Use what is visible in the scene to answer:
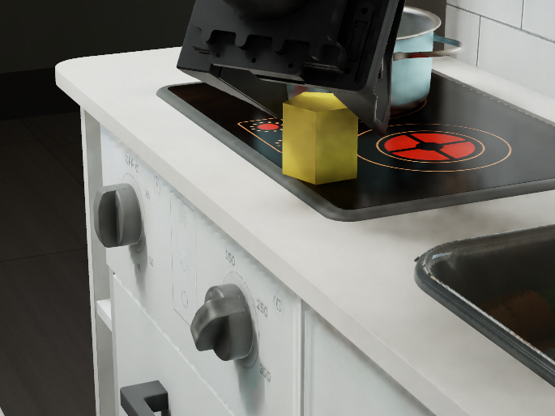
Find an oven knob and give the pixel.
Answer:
[230, 316]

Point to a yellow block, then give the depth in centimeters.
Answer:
(332, 131), 70.4 centimeters

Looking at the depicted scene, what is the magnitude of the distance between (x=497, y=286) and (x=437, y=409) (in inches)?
5.43

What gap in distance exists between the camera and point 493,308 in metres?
0.633

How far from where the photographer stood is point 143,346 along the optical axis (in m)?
0.891

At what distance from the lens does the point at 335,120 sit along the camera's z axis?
0.703m

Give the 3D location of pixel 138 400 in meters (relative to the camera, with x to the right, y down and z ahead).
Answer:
(-0.088, 0.122, 0.845)

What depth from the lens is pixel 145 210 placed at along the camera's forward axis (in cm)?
84.4

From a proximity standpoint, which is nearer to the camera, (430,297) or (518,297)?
(430,297)

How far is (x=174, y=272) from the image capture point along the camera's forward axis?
0.807 metres

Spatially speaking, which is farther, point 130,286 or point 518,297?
point 130,286

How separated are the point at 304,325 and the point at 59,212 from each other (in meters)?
1.691

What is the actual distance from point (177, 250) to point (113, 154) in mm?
124

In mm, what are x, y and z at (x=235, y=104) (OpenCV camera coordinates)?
(-27, -66, 858)

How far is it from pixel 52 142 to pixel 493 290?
2.103m

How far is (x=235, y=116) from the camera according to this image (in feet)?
2.728

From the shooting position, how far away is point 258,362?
69.9 centimetres

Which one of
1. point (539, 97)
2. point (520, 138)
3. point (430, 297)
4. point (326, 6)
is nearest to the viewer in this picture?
point (430, 297)

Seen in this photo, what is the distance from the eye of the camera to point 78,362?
174.9 cm
